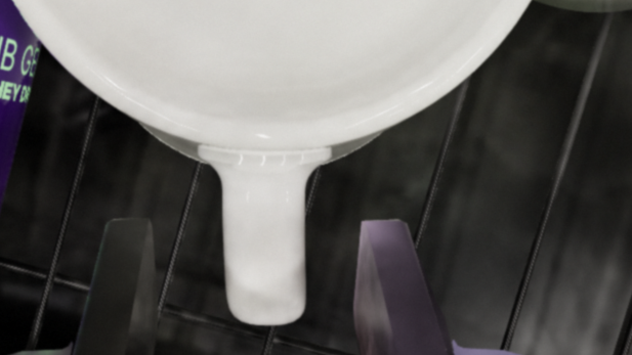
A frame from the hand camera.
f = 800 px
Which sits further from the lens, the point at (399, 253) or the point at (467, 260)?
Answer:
the point at (467, 260)
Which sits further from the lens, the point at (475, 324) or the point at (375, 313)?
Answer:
the point at (475, 324)
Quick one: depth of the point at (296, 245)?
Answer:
about 12.4cm
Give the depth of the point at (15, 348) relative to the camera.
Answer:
about 19.8cm
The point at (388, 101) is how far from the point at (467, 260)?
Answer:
about 12.9cm
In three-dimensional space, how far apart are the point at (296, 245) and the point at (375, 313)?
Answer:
about 1.8cm
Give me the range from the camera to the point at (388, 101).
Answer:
about 9.9cm
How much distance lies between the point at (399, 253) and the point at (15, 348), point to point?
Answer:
about 12.5cm
